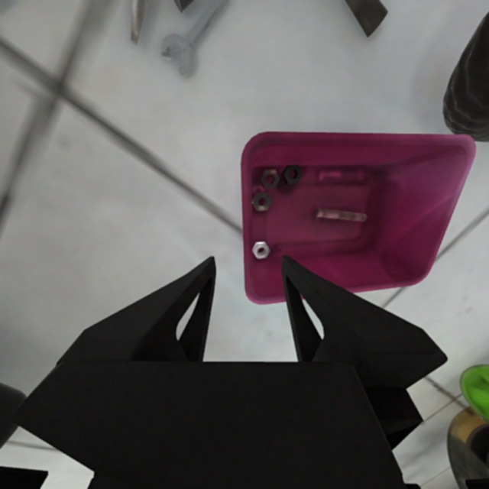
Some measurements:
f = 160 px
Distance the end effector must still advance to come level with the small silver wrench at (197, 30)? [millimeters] 104
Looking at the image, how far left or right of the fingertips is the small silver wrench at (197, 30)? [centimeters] 4.0 to the left
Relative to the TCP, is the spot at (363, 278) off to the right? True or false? True
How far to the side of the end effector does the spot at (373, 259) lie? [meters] 0.156 to the right
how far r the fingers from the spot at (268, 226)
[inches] 3.2
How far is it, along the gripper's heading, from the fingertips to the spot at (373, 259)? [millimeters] 71
